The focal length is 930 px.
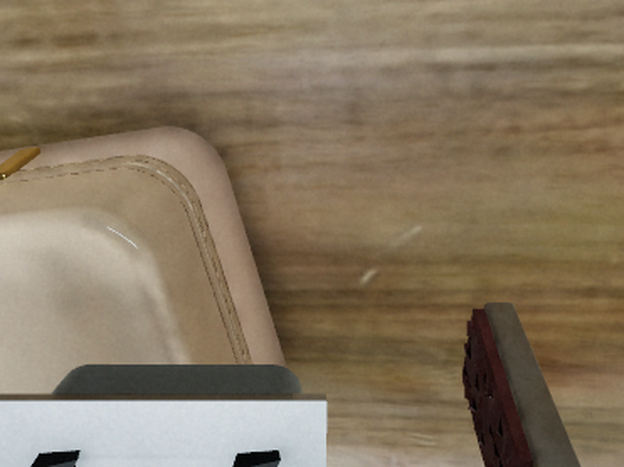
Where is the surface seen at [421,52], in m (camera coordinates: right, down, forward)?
(0.024, -0.040, 0.211)

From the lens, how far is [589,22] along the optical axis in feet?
0.653

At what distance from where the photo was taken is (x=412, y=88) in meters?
0.215

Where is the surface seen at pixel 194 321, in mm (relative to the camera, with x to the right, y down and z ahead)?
(-27, 20, 209)

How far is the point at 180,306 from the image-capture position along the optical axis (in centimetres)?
20.3

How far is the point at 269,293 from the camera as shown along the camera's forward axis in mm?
250

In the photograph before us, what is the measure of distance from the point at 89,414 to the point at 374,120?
15.7 cm

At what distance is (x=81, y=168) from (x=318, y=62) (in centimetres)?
6.1

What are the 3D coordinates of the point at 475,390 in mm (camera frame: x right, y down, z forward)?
(29, 28, 164)

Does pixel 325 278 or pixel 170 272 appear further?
pixel 325 278

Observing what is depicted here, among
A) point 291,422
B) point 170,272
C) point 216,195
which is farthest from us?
point 216,195

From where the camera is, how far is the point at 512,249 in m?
0.227

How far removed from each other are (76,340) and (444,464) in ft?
0.373

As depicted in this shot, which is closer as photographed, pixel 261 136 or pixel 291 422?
pixel 291 422

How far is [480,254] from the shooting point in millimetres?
229

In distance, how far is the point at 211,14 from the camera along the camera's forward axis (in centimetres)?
21.9

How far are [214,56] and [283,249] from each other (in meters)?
0.053

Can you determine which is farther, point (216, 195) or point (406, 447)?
point (406, 447)

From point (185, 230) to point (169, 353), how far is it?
2.8cm

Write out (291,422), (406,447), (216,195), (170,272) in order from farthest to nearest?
(406,447)
(216,195)
(170,272)
(291,422)

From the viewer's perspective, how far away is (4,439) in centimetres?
7.3

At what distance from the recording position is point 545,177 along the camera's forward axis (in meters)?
0.216

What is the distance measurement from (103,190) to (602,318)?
124mm
